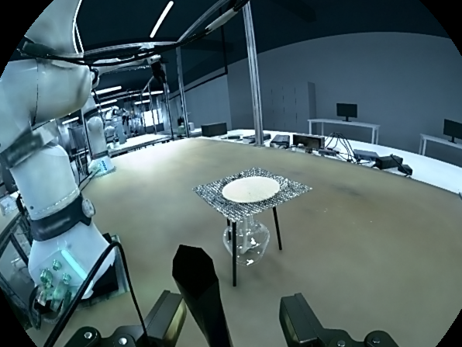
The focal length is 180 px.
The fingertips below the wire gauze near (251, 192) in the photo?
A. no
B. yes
B. yes
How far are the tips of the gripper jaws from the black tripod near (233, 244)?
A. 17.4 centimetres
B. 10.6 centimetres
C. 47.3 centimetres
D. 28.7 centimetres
B. 10.6 centimetres
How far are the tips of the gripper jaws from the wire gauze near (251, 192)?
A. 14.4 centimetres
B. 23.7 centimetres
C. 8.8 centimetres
A. 14.4 centimetres
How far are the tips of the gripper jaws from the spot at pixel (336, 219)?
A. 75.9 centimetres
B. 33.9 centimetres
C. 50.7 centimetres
B. 33.9 centimetres
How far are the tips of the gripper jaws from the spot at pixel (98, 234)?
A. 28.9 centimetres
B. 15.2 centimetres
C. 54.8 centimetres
A. 28.9 centimetres
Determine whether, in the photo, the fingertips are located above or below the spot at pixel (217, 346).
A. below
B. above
B. above
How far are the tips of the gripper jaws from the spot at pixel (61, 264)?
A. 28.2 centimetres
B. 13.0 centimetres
A. 28.2 centimetres
